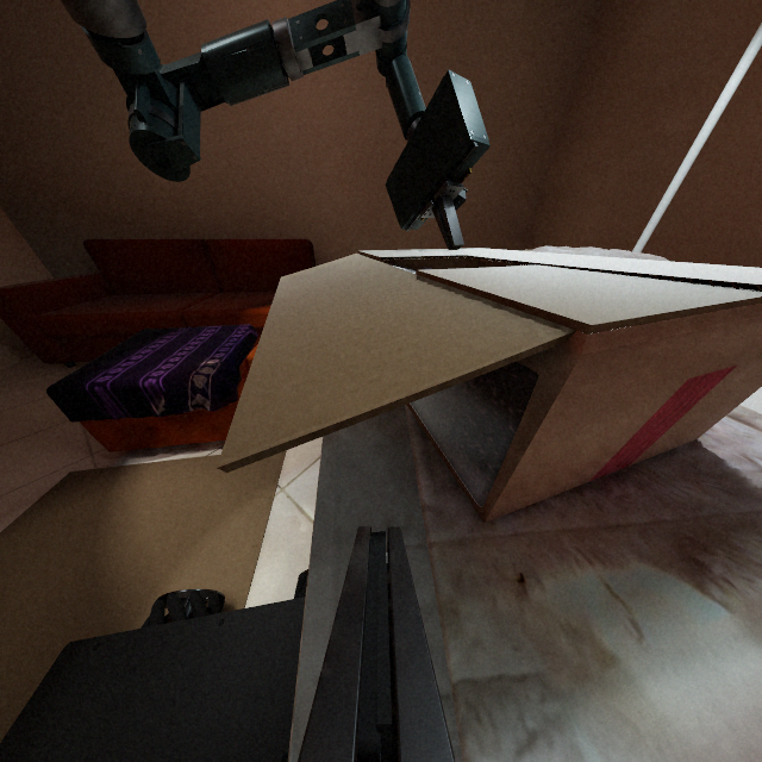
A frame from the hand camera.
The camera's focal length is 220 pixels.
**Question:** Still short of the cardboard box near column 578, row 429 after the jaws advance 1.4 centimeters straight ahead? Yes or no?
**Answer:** Yes

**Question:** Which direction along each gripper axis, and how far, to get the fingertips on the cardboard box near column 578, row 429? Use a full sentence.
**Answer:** You'd move 9.3 centimeters to the right, 3.5 centimeters up and 3.5 centimeters forward.

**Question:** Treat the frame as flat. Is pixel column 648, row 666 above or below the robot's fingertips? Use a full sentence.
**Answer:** In the frame, pixel column 648, row 666 is below the robot's fingertips.

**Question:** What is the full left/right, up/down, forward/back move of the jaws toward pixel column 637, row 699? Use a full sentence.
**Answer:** The fingertips need to go 10.3 centimeters to the right, 6.9 centimeters down and 2.0 centimeters forward.

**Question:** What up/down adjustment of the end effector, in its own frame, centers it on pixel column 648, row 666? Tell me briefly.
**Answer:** Shift 6.5 centimeters down.

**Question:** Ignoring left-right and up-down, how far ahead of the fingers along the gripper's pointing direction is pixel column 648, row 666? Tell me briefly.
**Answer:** Approx. 2.7 centimeters.

